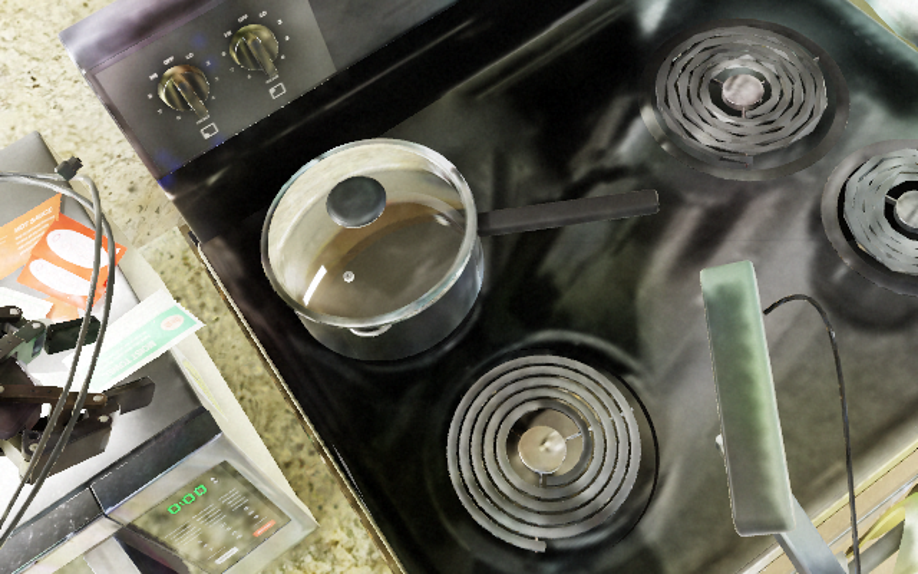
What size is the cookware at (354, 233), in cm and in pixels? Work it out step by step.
Physical size ≈ 20.1 cm
Edge pixels: (261, 233), (472, 233)
Apparent size = 472 - 261 = 211 px
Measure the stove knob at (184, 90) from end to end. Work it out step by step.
Physical size ≈ 4.4 cm
Edge pixels: (157, 88), (209, 92)
Apparent size = √((209 - 157)² + (92 - 88)²) = 52 px
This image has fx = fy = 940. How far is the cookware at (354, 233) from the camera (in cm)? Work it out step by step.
Distance from the camera = focal length · physical size / apparent size = 940 · 20.1 / 211 = 89.5 cm
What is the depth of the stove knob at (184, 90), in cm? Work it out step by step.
Distance from the camera = focal length · physical size / apparent size = 940 · 4.4 / 52 = 79.5 cm
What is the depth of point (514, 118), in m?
1.044
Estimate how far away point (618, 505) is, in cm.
82.0
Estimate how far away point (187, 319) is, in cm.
70.3
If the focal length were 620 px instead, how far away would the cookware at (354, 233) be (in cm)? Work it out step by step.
Distance from the camera = focal length · physical size / apparent size = 620 · 20.1 / 211 = 59.1 cm
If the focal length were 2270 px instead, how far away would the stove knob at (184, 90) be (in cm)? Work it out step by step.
Distance from the camera = focal length · physical size / apparent size = 2270 · 4.4 / 52 = 192.1 cm
